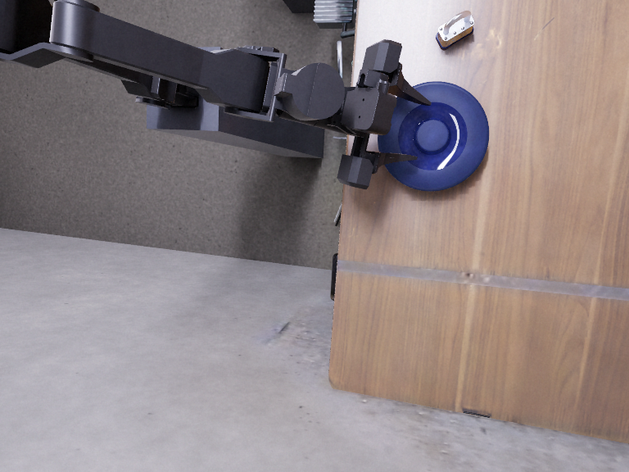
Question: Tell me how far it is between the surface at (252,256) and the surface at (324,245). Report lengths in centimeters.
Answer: 28.9 cm

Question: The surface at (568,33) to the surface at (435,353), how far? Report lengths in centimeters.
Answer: 51.8 cm

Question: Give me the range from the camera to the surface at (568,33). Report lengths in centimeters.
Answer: 63.5 cm

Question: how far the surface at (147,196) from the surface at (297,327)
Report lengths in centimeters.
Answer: 104.2 cm

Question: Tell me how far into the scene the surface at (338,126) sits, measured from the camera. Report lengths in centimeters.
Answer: 55.3 cm

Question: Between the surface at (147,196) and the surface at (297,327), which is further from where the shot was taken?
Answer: The surface at (147,196)

